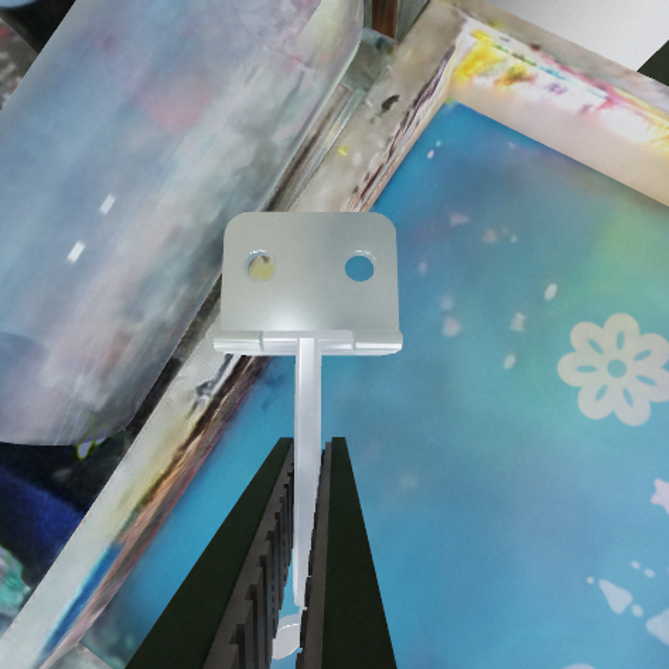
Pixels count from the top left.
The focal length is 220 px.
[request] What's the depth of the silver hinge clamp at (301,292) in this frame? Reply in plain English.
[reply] 6.7 centimeters.
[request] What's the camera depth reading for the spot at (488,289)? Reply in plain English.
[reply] Around 15.8 centimeters.
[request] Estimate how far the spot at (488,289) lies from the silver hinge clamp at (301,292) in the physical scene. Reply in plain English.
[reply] Around 15.4 centimeters, point to point.
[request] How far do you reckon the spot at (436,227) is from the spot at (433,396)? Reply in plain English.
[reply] Best guess: 12.6 centimeters.
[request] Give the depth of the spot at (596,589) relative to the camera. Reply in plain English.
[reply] The camera is 13.2 centimeters from the spot at (596,589).
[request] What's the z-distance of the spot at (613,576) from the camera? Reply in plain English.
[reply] About 13.3 centimeters from the camera.
